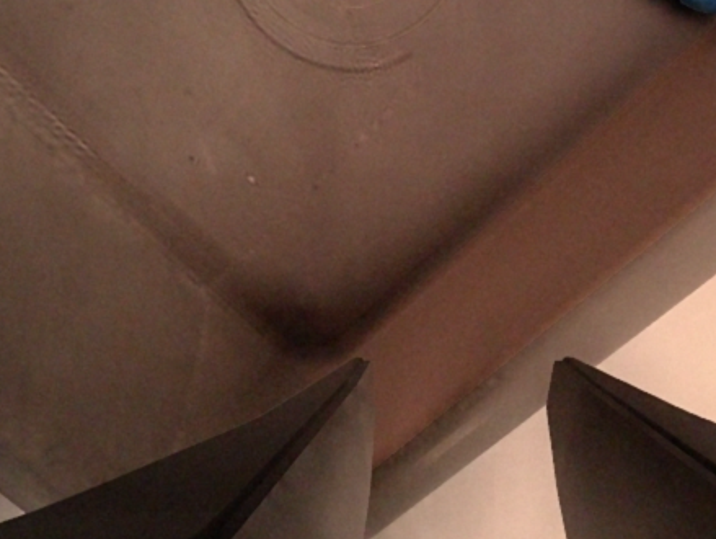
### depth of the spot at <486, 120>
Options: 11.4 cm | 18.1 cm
18.1 cm

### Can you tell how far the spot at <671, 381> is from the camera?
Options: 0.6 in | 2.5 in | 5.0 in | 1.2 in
5.0 in

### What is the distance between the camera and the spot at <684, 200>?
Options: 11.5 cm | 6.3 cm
11.5 cm

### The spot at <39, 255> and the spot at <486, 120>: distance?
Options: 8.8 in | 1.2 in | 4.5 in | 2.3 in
4.5 in

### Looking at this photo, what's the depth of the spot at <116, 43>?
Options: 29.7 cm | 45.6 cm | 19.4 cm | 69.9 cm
19.4 cm

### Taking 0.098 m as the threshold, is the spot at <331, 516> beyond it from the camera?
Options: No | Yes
No

